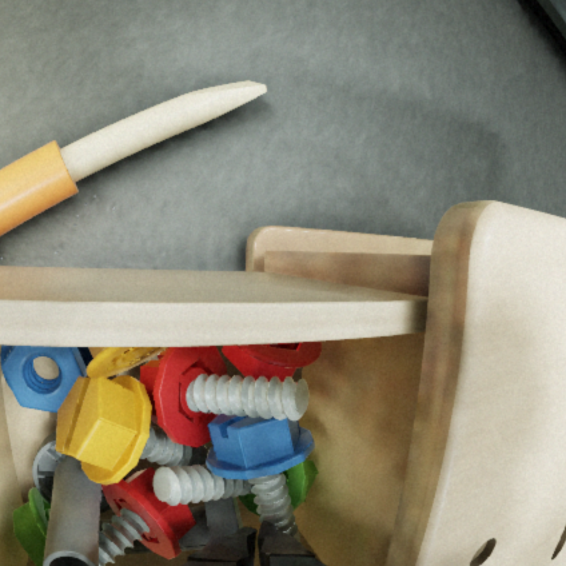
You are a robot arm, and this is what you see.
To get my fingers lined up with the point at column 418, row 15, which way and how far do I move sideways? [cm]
8.6 cm right

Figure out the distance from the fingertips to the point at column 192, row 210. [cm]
11.5 cm

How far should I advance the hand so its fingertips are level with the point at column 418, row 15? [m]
0.080 m

